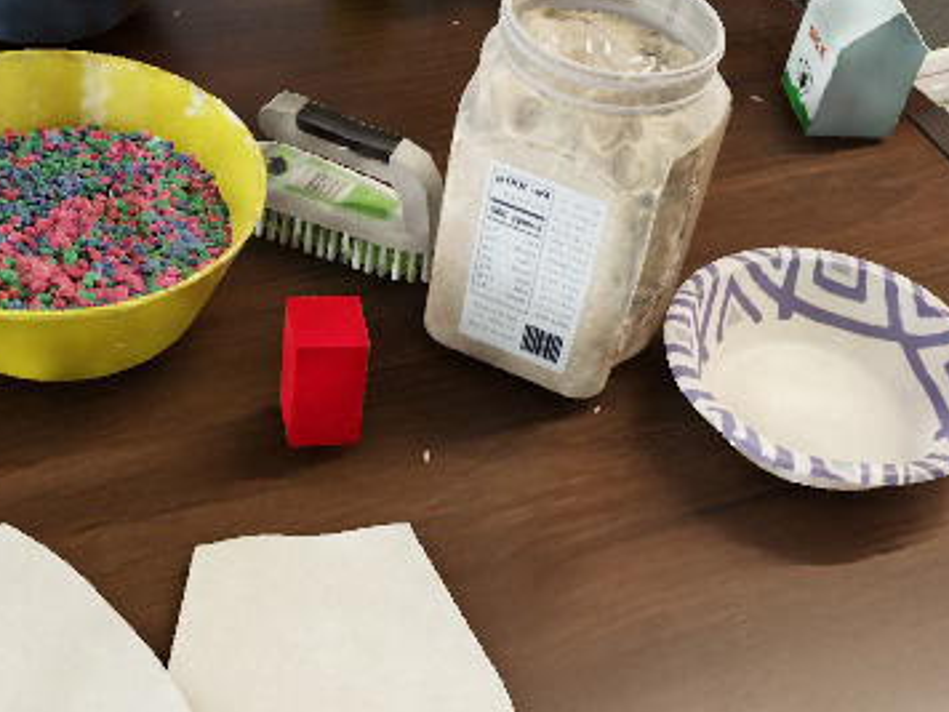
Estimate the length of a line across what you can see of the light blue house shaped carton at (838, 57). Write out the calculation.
Actual size ≈ 6.9 cm
Edge pixels: (794, 41), (913, 84)
Apparent size = √((913 - 794)² + (84 - 41)²) = 127 px
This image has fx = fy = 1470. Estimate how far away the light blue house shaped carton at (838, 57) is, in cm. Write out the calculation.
Distance from the camera = focal length · actual size / apparent size = 1470 · 6.9 / 127 = 79.9 cm
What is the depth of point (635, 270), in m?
0.59
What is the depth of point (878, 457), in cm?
64.9
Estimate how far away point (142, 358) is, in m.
0.62
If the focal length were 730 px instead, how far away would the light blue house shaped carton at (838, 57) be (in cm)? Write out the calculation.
Distance from the camera = focal length · actual size / apparent size = 730 · 6.9 / 127 = 39.7 cm
